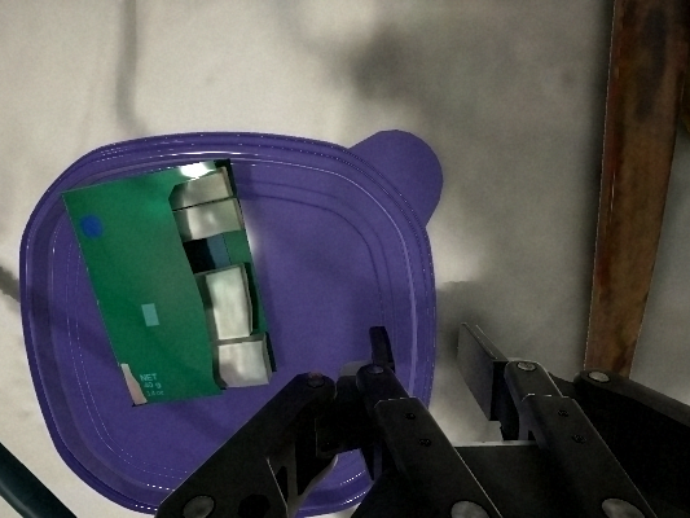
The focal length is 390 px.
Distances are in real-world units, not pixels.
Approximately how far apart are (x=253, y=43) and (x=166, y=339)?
0.12m

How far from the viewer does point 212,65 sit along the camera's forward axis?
146 millimetres

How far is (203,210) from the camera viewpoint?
14.1cm

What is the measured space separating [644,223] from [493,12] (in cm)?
9.6

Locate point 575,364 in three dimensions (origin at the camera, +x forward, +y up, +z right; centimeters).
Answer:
(17.0, -4.6, 10.1)

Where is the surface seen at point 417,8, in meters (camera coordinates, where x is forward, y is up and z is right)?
(0.142, 0.092, 0.027)

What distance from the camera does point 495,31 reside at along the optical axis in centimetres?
14.3

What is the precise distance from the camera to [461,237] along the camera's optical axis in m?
0.16

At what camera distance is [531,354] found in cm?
16.9

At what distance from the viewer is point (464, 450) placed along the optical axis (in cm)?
8.8

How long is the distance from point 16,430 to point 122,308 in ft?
0.31

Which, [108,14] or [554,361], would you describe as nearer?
[108,14]

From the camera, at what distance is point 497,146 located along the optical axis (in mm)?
152

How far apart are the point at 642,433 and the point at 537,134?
106mm

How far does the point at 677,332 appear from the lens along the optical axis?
0.17 metres
